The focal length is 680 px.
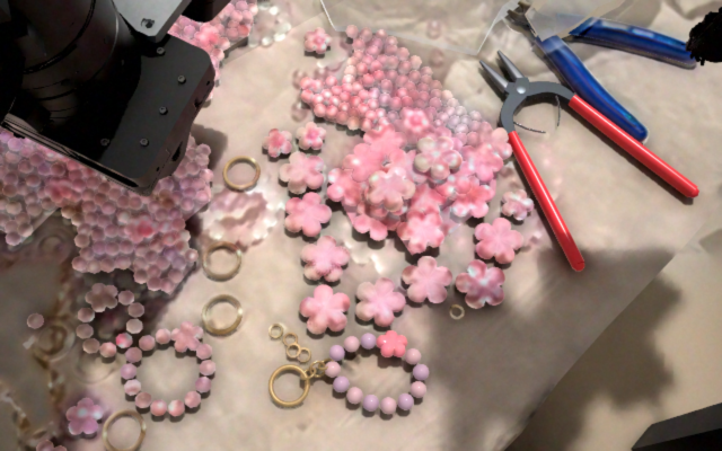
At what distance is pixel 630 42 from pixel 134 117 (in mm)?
315

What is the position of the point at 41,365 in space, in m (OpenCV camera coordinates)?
(-0.174, 0.077, 0.368)

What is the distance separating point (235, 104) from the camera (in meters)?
0.43

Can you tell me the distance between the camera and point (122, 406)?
0.36 m

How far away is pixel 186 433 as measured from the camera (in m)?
0.35

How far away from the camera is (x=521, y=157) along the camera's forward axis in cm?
40.0

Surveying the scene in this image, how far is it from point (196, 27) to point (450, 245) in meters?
0.22

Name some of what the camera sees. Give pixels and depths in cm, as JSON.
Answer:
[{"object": "red handled pliers", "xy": [512, 102], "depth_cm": 41.7}, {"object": "blue handled cutters", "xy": [601, 100], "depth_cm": 41.5}, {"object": "large pink flower bead", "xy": [432, 153], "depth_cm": 38.7}]

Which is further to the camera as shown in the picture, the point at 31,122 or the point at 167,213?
the point at 167,213

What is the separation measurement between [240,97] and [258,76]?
0.064 ft

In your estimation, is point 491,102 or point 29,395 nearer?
point 29,395

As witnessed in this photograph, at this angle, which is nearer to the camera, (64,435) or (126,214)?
(64,435)

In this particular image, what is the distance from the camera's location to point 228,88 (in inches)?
17.16

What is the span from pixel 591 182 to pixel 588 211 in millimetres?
20

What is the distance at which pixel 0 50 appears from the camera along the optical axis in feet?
0.68

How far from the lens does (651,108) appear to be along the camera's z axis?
42.2 cm

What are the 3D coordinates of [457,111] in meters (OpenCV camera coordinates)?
(0.059, -0.070, 0.414)

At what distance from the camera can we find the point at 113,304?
374 millimetres
